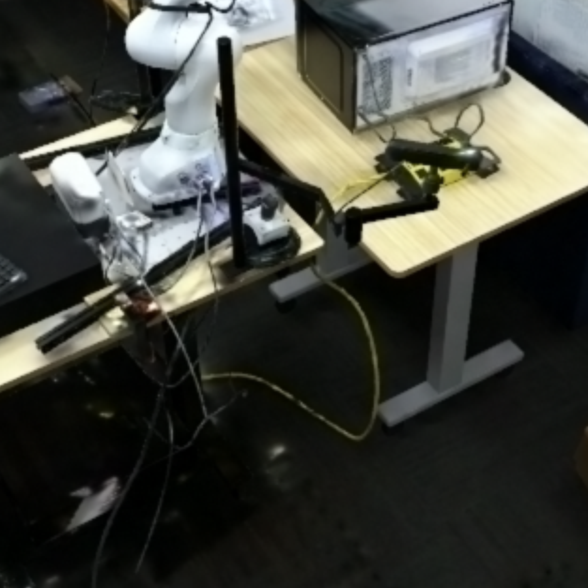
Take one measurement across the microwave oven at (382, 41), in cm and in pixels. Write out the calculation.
Physical size: about 51.8 cm
Edges: (297, 47), (510, 34)
Apparent size = sqrt((510 - 297)^2 + (47 - 34)^2) = 213 px
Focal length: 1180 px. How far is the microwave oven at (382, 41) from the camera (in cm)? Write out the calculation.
Depth = focal length * physical size / apparent size = 1180 * 51.8 / 213 = 287.0 cm
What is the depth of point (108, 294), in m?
2.480
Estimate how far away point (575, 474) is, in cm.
317.7
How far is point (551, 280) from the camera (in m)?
3.523
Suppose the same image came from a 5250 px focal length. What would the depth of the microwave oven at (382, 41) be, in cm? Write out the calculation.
Depth = focal length * physical size / apparent size = 5250 * 51.8 / 213 = 1276.8 cm
